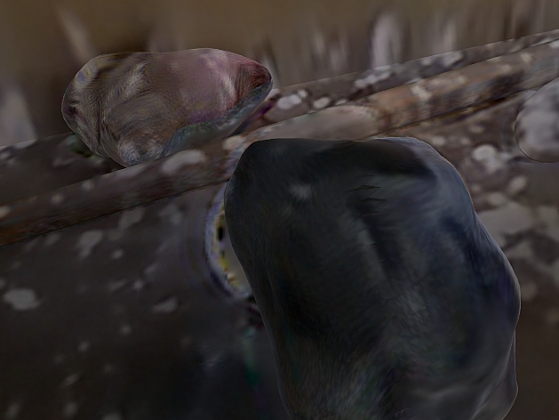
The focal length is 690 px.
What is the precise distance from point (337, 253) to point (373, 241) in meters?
0.016

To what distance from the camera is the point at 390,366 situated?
280mm

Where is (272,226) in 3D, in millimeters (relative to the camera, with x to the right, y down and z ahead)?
(-3, 7, 303)

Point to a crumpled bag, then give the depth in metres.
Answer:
[147, 113], 0.610 metres

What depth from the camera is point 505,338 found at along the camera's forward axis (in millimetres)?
308

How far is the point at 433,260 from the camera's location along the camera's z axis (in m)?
0.277

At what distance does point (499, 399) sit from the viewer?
1.151 feet

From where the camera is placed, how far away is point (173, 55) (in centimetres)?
63.5

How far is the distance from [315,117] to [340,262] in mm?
353

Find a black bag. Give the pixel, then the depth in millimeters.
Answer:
[387,319], 275 millimeters

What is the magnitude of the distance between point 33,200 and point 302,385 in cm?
41.8

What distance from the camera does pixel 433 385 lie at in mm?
294

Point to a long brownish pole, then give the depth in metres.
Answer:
(123,185), 0.618 metres

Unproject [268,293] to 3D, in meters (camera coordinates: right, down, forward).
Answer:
(-0.005, 0.038, 0.317)

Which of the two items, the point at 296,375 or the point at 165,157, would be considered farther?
the point at 165,157

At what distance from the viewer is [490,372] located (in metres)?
0.311

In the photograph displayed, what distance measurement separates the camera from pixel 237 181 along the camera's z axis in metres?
0.362

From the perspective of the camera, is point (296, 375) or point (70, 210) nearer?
point (296, 375)

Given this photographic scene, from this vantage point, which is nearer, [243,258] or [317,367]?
[317,367]

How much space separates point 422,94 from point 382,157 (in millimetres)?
339
